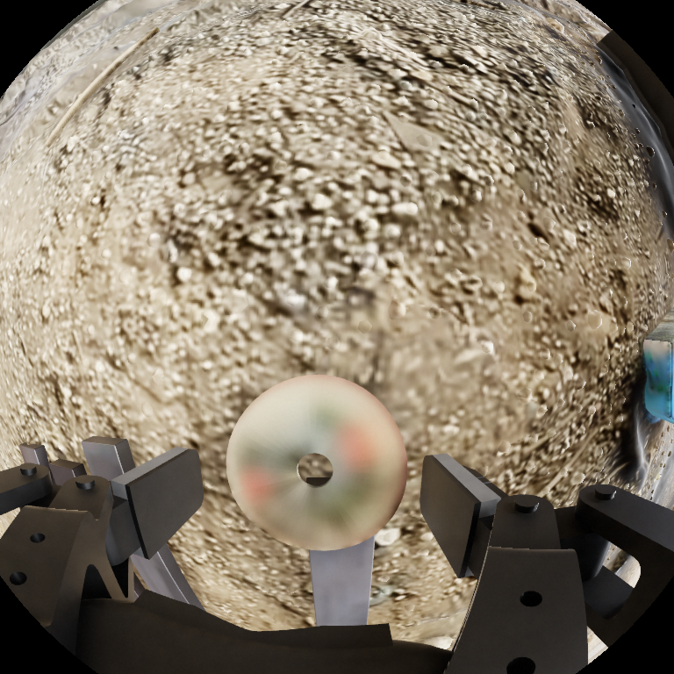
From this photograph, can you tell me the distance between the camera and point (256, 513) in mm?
79

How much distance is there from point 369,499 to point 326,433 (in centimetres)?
2.6

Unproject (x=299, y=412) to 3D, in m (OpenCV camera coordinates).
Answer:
(-0.012, 0.023, 0.087)

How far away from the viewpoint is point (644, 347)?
0.289 ft

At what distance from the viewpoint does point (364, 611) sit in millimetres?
86

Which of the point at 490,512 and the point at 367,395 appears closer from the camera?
the point at 490,512

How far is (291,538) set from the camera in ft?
0.253

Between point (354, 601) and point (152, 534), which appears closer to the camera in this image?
point (152, 534)

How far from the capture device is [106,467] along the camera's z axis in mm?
81

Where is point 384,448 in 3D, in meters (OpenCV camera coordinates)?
(0.015, 0.035, 0.084)

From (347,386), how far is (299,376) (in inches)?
0.60

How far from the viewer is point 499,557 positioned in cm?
2.3

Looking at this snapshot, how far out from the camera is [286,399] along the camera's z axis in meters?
0.087

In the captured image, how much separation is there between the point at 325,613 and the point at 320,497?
75 mm

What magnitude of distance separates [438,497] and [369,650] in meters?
0.057

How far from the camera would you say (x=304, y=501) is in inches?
3.16

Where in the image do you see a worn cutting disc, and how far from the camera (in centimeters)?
(357, 451), 8.4 centimeters

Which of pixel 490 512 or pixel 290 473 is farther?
pixel 290 473
